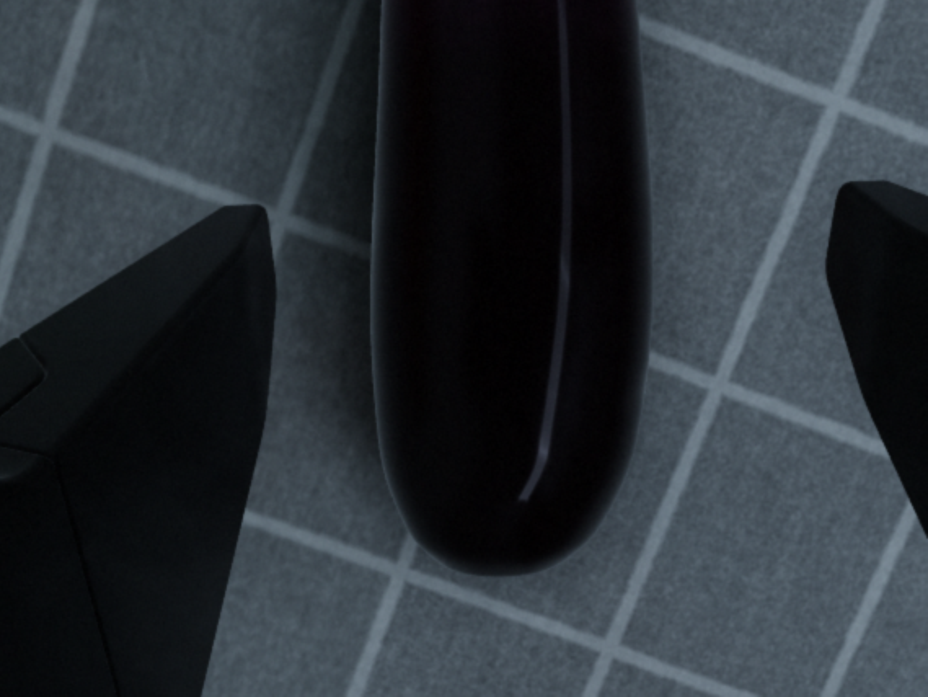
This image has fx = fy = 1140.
What distance separates the surface at (786,8) from the camera? Use centimeters. Just the number. -> 17.4
How far must the end effector move forward until its tips are level with the surface at (659,224)? Use centimeters. Just the number. -> 6.0
left/right distance from the fingertips to the surface at (478,75)
Use centimeters. -> 0.6 to the left
How far should the end effector advance along its axis to be level with the surface at (478,75)? Use centimeters. Just the number. -> 3.4
How far to the left or right of where the gripper is pointing is the surface at (786,8)? Use centimeters. -> 4.3 to the right
